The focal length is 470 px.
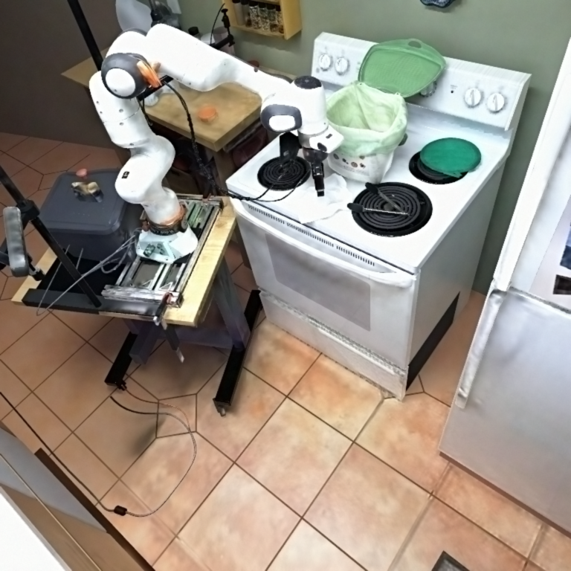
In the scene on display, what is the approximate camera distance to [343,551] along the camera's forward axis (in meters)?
1.704

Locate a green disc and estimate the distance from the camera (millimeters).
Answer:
(452,149), 1574 millimeters

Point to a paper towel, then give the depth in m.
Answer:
(332, 202), 1.509 m

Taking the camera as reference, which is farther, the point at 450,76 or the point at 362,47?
the point at 362,47

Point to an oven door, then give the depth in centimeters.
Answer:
(338,291), 168.5 centimeters

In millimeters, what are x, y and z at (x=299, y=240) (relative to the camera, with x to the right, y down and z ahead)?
(50, -155, 1615)

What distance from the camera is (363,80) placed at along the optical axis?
1545 millimetres

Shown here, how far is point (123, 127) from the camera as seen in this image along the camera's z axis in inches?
49.79

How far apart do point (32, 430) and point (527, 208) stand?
225.8 cm

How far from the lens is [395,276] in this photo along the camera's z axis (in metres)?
1.368

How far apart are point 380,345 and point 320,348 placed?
443mm

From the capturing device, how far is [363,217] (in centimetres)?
145.1

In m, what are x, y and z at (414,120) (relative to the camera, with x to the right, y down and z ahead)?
(0.467, -0.599, 1.699)

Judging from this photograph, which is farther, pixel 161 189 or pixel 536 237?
pixel 161 189

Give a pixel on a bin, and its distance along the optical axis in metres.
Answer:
[396,79], 1.520 metres

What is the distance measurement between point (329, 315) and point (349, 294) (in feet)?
0.770

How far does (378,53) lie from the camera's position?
5.196 ft

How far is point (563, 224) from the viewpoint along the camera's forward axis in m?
0.797

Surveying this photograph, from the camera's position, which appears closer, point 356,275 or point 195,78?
point 195,78

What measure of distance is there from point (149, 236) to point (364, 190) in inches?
29.17

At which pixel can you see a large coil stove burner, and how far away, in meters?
[392, 219], 1.427 meters

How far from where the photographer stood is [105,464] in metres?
2.036
